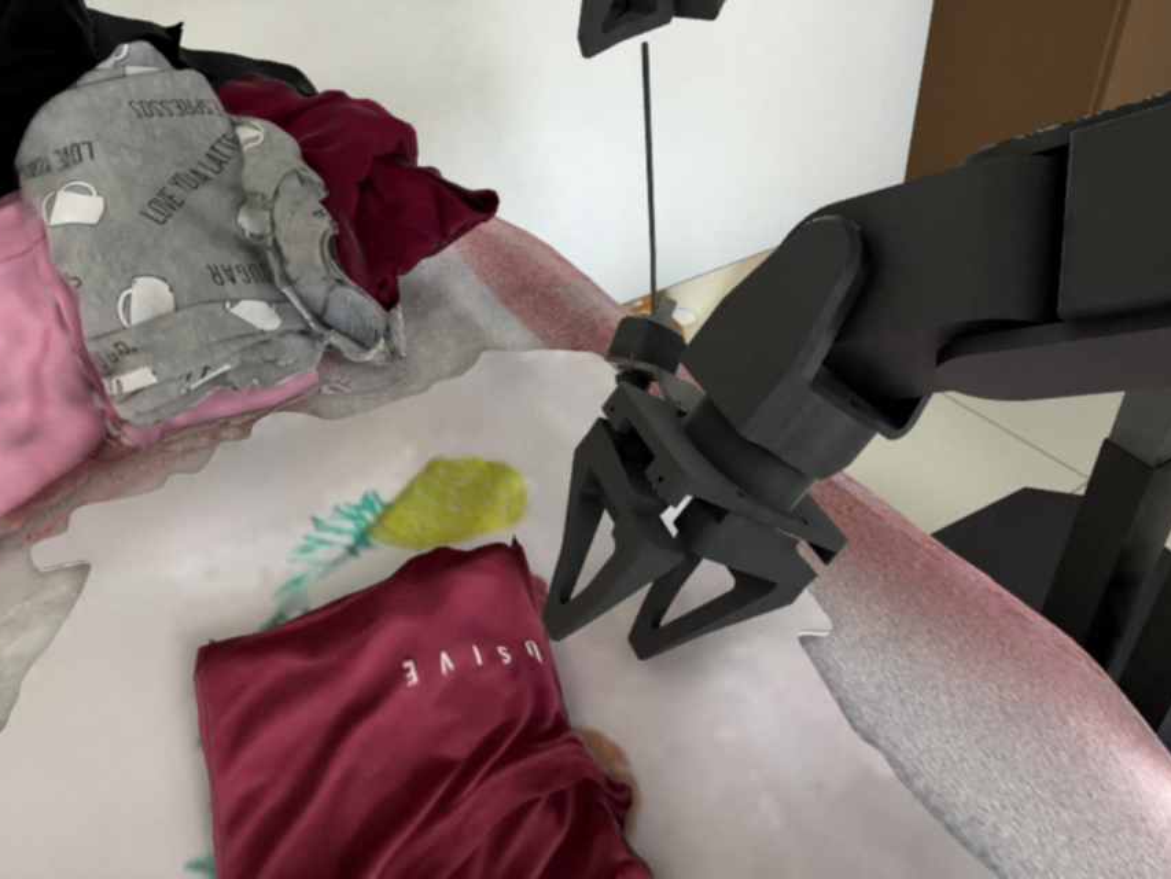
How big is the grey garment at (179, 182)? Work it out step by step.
Real size ≈ 22.8 cm
Edge pixels: (118, 44), (271, 388)
Size in the image = sqrt((271 - 118)^2 + (388 - 44)^2) = 376 px
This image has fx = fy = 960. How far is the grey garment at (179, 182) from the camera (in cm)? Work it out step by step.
Distance from the camera = focal length * real size / size in the image = 960 * 22.8 / 376 = 58.2 cm
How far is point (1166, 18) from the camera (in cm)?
183.8
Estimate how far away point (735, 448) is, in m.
0.36
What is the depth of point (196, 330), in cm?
54.2
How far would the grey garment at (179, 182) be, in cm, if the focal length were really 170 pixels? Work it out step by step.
Distance from the camera = focal length * real size / size in the image = 170 * 22.8 / 376 = 10.3 cm
